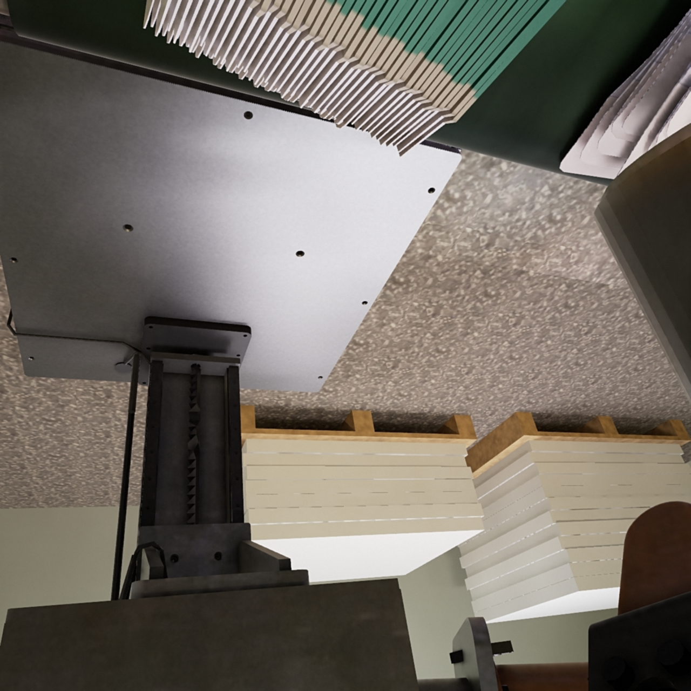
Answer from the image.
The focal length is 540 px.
The camera sees the spot at pixel 411,75 at a depth of 5 inches.
The photo places the spot at pixel 560,53 at a depth of 10 inches.
From the lens, the spot at pixel 310,340 is about 38 inches away.
The spot at pixel 2,136 and the spot at pixel 253,193 are 11 inches apart.
As for the spot at pixel 484,344 and the spot at pixel 253,193, the farther away is the spot at pixel 484,344.
In this image, the depth of the spot at pixel 2,136 is roughly 22 inches.
